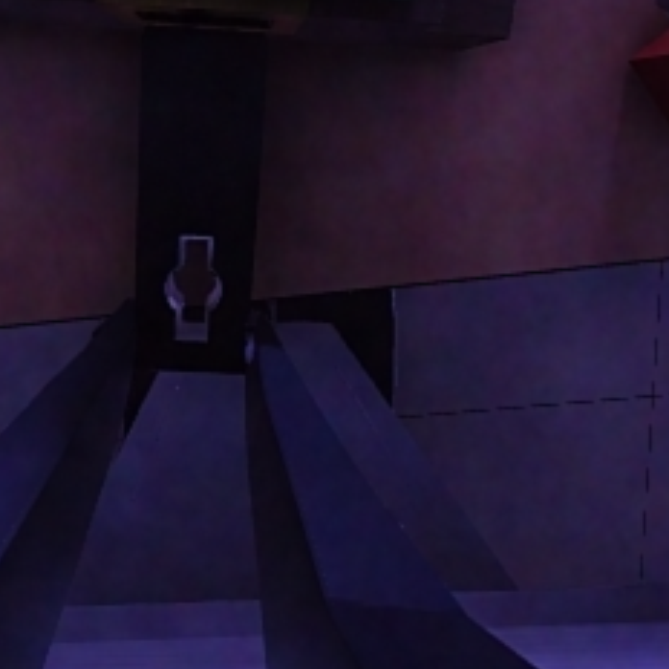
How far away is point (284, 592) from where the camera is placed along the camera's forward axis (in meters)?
0.08

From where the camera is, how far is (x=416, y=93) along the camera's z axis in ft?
0.38

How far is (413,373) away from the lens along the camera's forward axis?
1107 millimetres

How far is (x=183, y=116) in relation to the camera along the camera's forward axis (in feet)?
0.24

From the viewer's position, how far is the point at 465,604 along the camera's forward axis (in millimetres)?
278

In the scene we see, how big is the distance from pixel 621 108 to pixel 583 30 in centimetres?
2.6

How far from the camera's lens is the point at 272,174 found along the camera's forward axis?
118 millimetres

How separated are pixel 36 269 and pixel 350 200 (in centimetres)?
9.8

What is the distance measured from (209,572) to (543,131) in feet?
1.39

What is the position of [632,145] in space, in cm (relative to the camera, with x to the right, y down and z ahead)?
(8.6, -6.1, 13.8)

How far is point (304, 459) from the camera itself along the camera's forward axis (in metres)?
0.08

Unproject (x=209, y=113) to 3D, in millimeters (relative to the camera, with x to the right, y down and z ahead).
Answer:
(-25, -45, 76)

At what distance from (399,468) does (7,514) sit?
1.701 ft

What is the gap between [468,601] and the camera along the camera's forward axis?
0.28 meters
